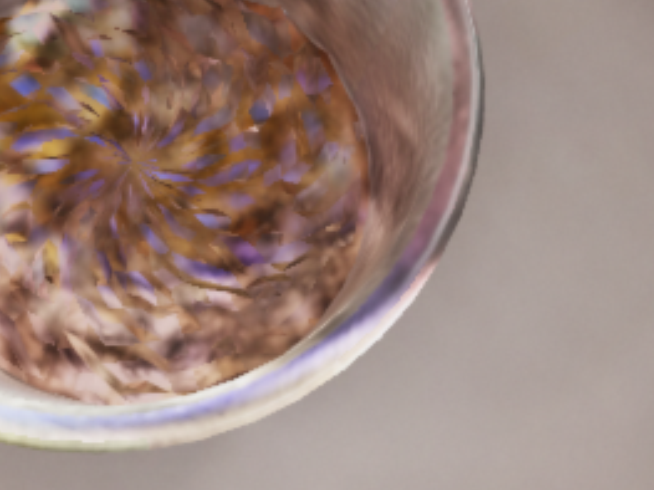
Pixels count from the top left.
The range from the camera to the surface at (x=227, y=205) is 0.182 m.
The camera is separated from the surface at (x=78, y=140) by 0.184 m.
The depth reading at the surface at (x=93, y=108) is 0.186 m.
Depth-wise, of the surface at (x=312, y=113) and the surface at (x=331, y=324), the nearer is the surface at (x=331, y=324).
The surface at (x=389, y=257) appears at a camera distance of 0.152 m.
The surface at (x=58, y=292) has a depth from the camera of 0.179 m.
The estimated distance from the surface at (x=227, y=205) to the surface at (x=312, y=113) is 0.018 m.
